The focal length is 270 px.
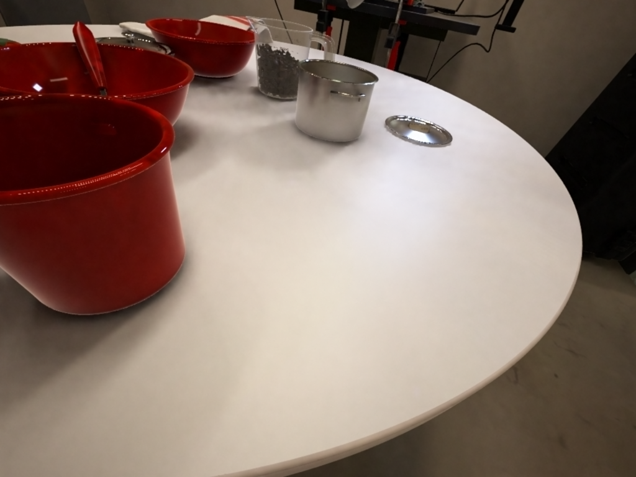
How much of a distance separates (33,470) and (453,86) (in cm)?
220.0

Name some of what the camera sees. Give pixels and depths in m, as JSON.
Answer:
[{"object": "clear container", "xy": [279, 48], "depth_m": 0.365}, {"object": "red mug", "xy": [68, 172], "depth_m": 0.152}, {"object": "flat silver lid", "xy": [409, 131], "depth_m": 0.391}, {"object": "steel pot", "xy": [333, 84], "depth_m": 0.291}, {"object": "red spoon", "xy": [90, 47], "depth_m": 0.272}]

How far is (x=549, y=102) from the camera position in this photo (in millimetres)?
1654

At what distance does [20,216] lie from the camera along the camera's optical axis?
8.9 centimetres

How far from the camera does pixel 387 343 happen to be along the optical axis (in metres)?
0.15

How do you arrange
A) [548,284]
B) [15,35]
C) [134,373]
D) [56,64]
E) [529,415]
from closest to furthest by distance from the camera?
[134,373] < [548,284] < [56,64] < [15,35] < [529,415]

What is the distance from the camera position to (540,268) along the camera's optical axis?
0.722 feet

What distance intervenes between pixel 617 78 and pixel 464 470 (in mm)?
1818

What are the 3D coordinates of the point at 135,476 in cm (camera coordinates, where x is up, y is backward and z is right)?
(-8.7, -10.0, -6.7)

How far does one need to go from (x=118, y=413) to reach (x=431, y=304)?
17.1cm

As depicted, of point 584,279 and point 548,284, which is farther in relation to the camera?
point 584,279

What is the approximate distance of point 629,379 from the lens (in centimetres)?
98.2

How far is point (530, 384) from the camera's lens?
91.7cm

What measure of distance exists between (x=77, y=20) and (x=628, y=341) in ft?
9.22

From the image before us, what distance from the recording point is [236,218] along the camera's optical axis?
0.684 ft

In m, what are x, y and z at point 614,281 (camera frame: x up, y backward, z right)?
(-0.215, -1.366, 1.476)

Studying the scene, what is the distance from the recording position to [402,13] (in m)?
0.69
